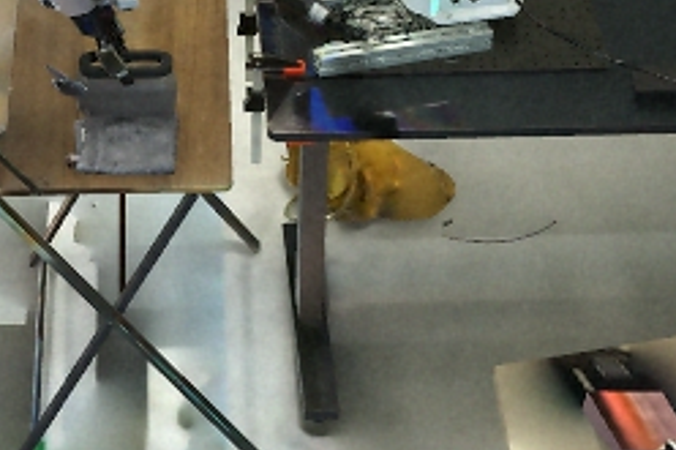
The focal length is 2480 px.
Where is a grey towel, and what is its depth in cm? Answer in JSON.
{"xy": [110, 137], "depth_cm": 450.7}
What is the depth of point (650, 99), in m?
4.48
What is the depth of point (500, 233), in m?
5.38
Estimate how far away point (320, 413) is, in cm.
491.1
